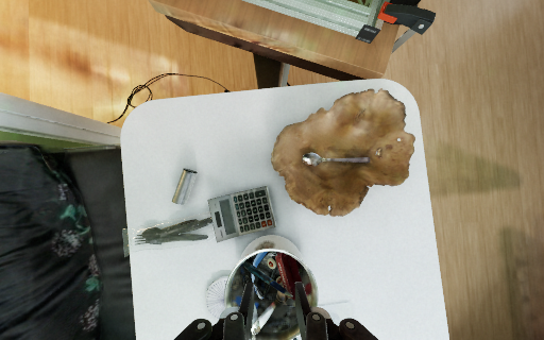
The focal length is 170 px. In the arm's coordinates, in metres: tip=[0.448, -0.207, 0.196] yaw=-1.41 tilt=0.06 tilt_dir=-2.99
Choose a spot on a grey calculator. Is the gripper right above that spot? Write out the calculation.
Grey calculator: pixel (243, 217)
Spot straight below the gripper: (272, 217)
Error right in the picture ~ -0.070 m
Error up in the picture ~ 0.000 m
Picture right, in the arm's axes = (cos(yaw), sin(yaw)) = (cos(-1.41), sin(-1.41)) = (0.160, -0.987)
Picture up, in the arm's axes = (-sin(yaw), cos(yaw)) = (0.987, 0.160)
Move = error right * picture right + error up * picture up = -0.070 * (0.160, -0.987) + 0.000 * (0.987, 0.160) = (-0.011, 0.069) m
Target = tip + move = (0.448, -0.207) + (-0.011, 0.069) = (0.437, -0.138) m
Distance to move = sqrt((-0.011)**2 + 0.069**2) = 0.070 m
Lined up (within 0.02 m)? 0.070 >= 0.02, so no
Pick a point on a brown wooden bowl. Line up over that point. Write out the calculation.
Brown wooden bowl: pixel (380, 128)
Spot straight below the gripper: (272, 217)
Error right in the picture ~ 0.241 m
Error up in the picture ~ 0.207 m
Picture right, in the arm's axes = (cos(yaw), sin(yaw)) = (cos(-1.41), sin(-1.41)) = (0.160, -0.987)
Picture up, in the arm's axes = (-sin(yaw), cos(yaw)) = (0.987, 0.160)
Move = error right * picture right + error up * picture up = 0.241 * (0.160, -0.987) + 0.207 * (0.987, 0.160) = (0.243, -0.205) m
Target = tip + move = (0.448, -0.207) + (0.243, -0.205) = (0.691, -0.412) m
Distance to move = sqrt(0.243**2 + (-0.205)**2) = 0.318 m
Lined up to begin with (within 0.02 m)? 0.318 >= 0.02, so no
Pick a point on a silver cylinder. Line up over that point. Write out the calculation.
Silver cylinder: pixel (185, 176)
Spot straight below the gripper: (272, 217)
Error right in the picture ~ -0.202 m
Error up in the picture ~ 0.097 m
Picture right, in the arm's axes = (cos(yaw), sin(yaw)) = (cos(-1.41), sin(-1.41)) = (0.160, -0.987)
Picture up, in the arm's axes = (-sin(yaw), cos(yaw)) = (0.987, 0.160)
Move = error right * picture right + error up * picture up = -0.202 * (0.160, -0.987) + 0.097 * (0.987, 0.160) = (0.063, 0.215) m
Target = tip + move = (0.448, -0.207) + (0.063, 0.215) = (0.511, 0.008) m
Distance to move = sqrt(0.063**2 + 0.215**2) = 0.224 m
Lined up to begin with (within 0.02 m)? 0.224 >= 0.02, so no
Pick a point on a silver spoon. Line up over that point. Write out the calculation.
Silver spoon: pixel (313, 157)
Spot straight below the gripper: (272, 217)
Error right in the picture ~ 0.098 m
Error up in the picture ~ 0.143 m
Picture right, in the arm's axes = (cos(yaw), sin(yaw)) = (cos(-1.41), sin(-1.41)) = (0.160, -0.987)
Picture up, in the arm's axes = (-sin(yaw), cos(yaw)) = (0.987, 0.160)
Move = error right * picture right + error up * picture up = 0.098 * (0.160, -0.987) + 0.143 * (0.987, 0.160) = (0.157, -0.074) m
Target = tip + move = (0.448, -0.207) + (0.157, -0.074) = (0.605, -0.281) m
Distance to move = sqrt(0.157**2 + (-0.074)**2) = 0.174 m
Lined up to begin with (within 0.02 m)? 0.174 >= 0.02, so no
